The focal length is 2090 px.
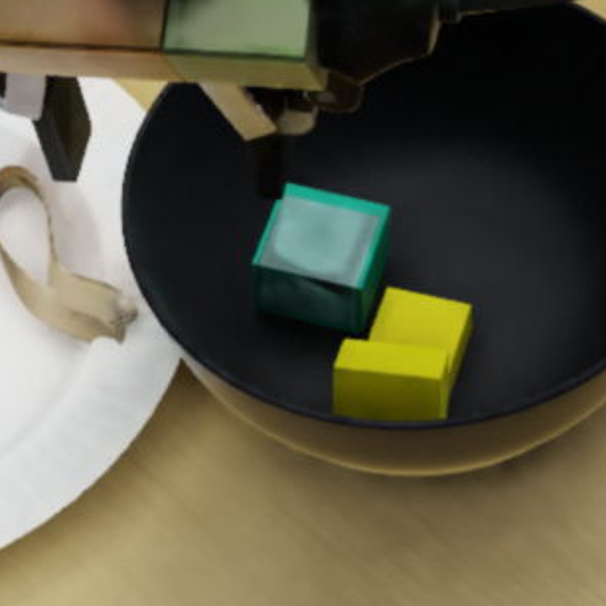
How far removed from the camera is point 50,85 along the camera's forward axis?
0.564 metres

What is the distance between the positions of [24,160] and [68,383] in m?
0.096

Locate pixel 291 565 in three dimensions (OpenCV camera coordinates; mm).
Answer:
(-4, 76, 614)

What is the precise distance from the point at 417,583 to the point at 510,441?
5.8 centimetres

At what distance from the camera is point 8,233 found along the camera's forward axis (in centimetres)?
69.4

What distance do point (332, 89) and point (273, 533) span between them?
153 millimetres

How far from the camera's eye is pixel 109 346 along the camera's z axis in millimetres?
647

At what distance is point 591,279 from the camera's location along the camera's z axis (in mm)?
652

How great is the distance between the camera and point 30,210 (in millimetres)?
700

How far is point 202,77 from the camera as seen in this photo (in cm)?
40.1

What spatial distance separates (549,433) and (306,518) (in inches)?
3.24

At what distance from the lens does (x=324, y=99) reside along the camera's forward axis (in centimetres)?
53.5

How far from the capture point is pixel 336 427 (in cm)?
56.3

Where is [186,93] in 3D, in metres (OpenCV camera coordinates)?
(-0.036, -0.065, 0.643)

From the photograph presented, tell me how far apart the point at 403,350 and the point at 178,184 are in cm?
9.2

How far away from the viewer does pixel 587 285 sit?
2.138 feet

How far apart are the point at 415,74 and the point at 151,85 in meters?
0.104

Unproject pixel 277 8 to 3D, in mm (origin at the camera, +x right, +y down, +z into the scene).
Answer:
(-5, -54, 384)
